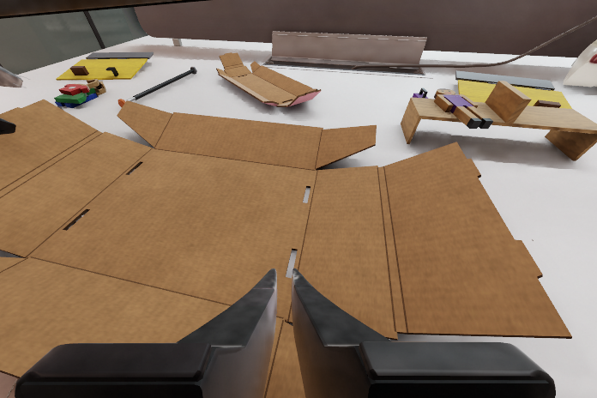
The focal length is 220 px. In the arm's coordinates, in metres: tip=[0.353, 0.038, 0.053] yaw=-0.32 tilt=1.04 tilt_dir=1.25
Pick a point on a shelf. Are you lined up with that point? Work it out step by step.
Shelf: pixel (581, 134)
Where the gripper would land if lowered vertically: (283, 312)
Gap right in the picture ≈ 0.348 m
Gap up in the picture ≈ 0.190 m
Picture right, in the arm's axes = (cos(yaw), sin(yaw)) = (cos(-0.32), sin(-0.32)) = (0.949, -0.315)
Picture up, in the arm's axes = (-sin(yaw), cos(yaw)) = (0.315, 0.949)
Move = gap right × picture right + gap up × picture up = 0.348 × (0.949, -0.315) + 0.190 × (0.315, 0.949) = (0.390, 0.071) m
New position = tip + move = (0.353, 0.038) + (0.390, 0.071) = (0.743, 0.109) m
Length of the move = √(0.390² + 0.071²) = 0.396 m
Lined up (within 0.02 m)? 0.396 ≥ 0.02, so no
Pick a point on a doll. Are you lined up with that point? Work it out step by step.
Doll: pixel (456, 106)
Where the gripper would land if lowered vertically: (283, 312)
Gap right in the picture ≈ 0.203 m
Gap up in the picture ≈ 0.215 m
Picture right, in the arm's axes = (cos(yaw), sin(yaw)) = (cos(-0.32), sin(-0.32)) = (0.949, -0.315)
Picture up, in the arm's axes = (-sin(yaw), cos(yaw)) = (0.315, 0.949)
Move = gap right × picture right + gap up × picture up = 0.203 × (0.949, -0.315) + 0.215 × (0.315, 0.949) = (0.260, 0.140) m
New position = tip + move = (0.353, 0.038) + (0.260, 0.140) = (0.613, 0.178) m
Length of the move = √(0.260² + 0.140²) = 0.295 m
Lined up (within 0.02 m)? 0.295 ≥ 0.02, so no
